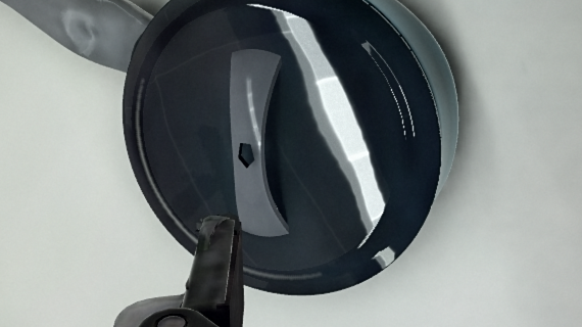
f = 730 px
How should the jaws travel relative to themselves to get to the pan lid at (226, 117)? left 0.051 m / up 0.005 m / forward 0.072 m
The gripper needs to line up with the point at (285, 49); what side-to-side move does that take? left 0.031 m
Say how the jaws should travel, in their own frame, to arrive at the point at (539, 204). right 0.054 m / down 0.025 m / forward 0.070 m
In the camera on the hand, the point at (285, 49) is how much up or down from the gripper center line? up 0.029 m
